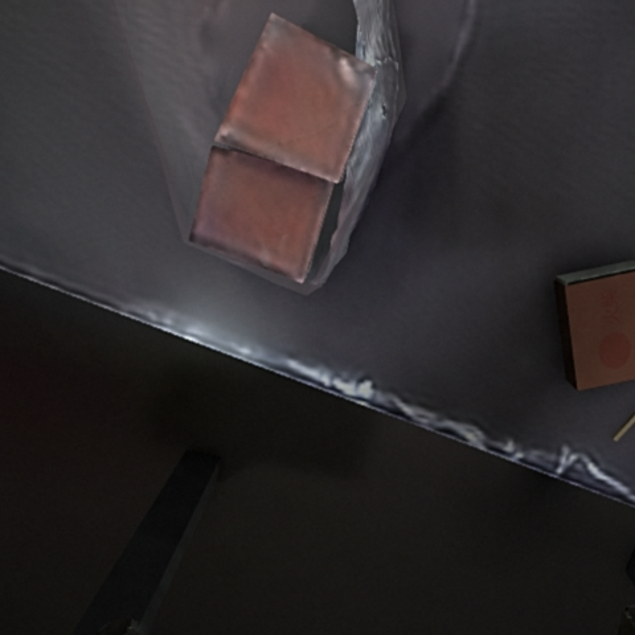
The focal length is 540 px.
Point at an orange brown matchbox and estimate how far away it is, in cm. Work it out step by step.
Pixel: (613, 340)
Opposite edges: (600, 267), (615, 383)
Apparent span = √((615 - 600)² + (383 - 267)²) = 117 px
Physical span ≈ 5.0 cm
Depth = focal length × physical span / apparent span = 540 × 5.0 / 117 = 23.1 cm
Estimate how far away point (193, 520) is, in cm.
60.1
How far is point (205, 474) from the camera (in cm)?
65.8
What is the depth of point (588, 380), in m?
0.23
